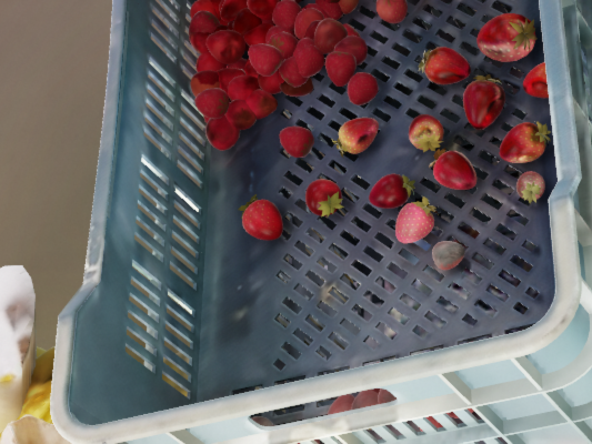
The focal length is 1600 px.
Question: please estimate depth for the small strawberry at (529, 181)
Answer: 4.0 feet

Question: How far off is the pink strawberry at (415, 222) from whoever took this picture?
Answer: 4.1 feet

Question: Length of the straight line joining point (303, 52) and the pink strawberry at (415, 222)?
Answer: 0.7 feet

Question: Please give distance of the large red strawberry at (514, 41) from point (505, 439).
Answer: 1.2 feet

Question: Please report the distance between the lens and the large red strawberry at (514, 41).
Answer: 4.2 feet

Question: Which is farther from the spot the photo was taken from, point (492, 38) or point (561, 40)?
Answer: Point (492, 38)

